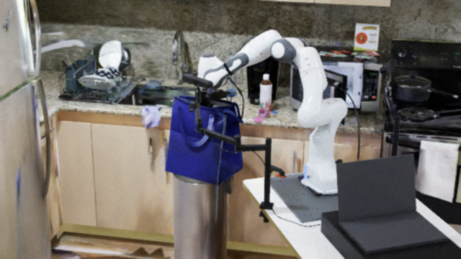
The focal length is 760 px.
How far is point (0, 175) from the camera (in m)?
3.405
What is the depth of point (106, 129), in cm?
428.4
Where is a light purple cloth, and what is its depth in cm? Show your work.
Position in the image: (153, 121)
Edge pixels: (142, 116), (160, 117)
Apparent span = sqrt((160 - 142)**2 + (117 - 116)**2) = 18 px
Actual span ~ 10.0 cm
Depth = focal length * actual span / apparent span = 760 * 10.0 / 18 = 422.2 cm
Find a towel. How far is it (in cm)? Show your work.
Position in the image: (433, 174)
Edge pixels: (434, 197), (440, 142)
Apparent span = sqrt((440 - 434)**2 + (197 - 142)**2) = 55 px
Actual span ~ 28.3 cm
Depth = focal length * actual span / apparent span = 760 * 28.3 / 55 = 391.1 cm
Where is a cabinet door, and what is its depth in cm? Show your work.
Position in the image: (127, 188)
Edge pixels: (94, 179), (160, 177)
Apparent span = sqrt((160 - 94)**2 + (179 - 177)**2) = 66 px
Actual span ~ 39.8 cm
Depth = focal length * actual span / apparent span = 760 * 39.8 / 66 = 458.3 cm
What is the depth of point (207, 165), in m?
3.781
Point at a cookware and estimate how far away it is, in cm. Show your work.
Position in the image: (414, 79)
Edge pixels: (393, 79), (429, 79)
Apparent span = 429 - 393 = 36 px
Actual span ~ 19.8 cm
Depth = focal length * actual span / apparent span = 760 * 19.8 / 36 = 418.0 cm
